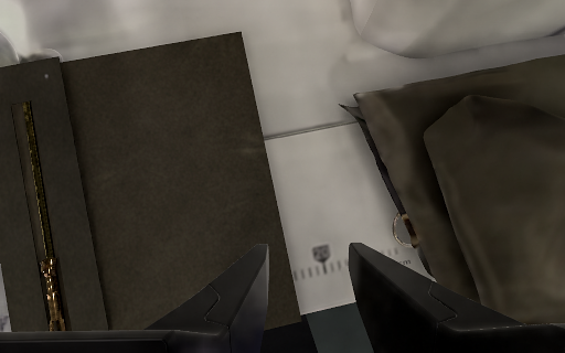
Compare point column 393, row 275 with point column 487, row 110: which one is closer to the camera?

point column 393, row 275

Please tell me the depth of point column 533, row 78 as seen from the camera. Roughly is fine.

0.18 meters

depth check: point column 254, row 264 vs point column 44, row 79, which is farther

point column 44, row 79

Is the camera more than 0.3 meters away from point column 63, row 126? (yes/no)

no

How far off is point column 273, row 131 from whoever took this picture? Roughly is fine.

0.20 meters

